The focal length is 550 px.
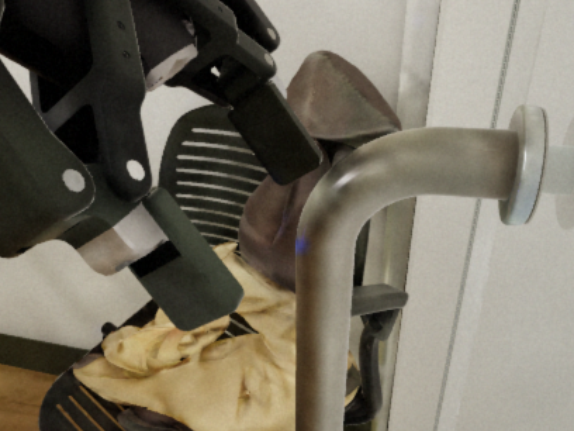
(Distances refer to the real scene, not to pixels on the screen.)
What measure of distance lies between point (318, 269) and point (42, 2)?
10.6 cm

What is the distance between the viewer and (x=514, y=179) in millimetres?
145

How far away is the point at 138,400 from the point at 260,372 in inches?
8.42

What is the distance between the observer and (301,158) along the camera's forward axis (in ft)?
0.710

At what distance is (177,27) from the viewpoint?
169mm

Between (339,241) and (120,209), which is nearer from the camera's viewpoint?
(120,209)

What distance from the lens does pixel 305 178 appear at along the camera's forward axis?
0.830m

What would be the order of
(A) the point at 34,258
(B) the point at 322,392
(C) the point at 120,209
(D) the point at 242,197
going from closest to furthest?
(C) the point at 120,209 → (B) the point at 322,392 → (D) the point at 242,197 → (A) the point at 34,258

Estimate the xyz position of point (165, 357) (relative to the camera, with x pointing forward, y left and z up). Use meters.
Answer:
(0.979, 0.223, -0.260)

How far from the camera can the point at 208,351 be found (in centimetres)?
93.5

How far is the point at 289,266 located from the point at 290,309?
2.75 inches

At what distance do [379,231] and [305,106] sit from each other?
16.79 inches

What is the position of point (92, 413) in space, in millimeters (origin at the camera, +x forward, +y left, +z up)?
(892, 331, -337)

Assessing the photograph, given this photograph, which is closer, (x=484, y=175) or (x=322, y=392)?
(x=484, y=175)

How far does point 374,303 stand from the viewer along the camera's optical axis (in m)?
0.715

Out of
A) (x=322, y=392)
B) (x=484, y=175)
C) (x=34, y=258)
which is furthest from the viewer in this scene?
(x=34, y=258)

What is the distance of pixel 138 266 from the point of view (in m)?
0.146

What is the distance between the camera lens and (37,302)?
4.827 ft

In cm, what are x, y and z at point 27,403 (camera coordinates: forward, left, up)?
(150.5, 75.3, -54.6)

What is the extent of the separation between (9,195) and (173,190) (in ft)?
3.121

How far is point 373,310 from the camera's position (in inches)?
28.29

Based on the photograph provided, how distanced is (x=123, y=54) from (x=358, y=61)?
2.919 ft

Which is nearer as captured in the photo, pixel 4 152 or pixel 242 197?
pixel 4 152
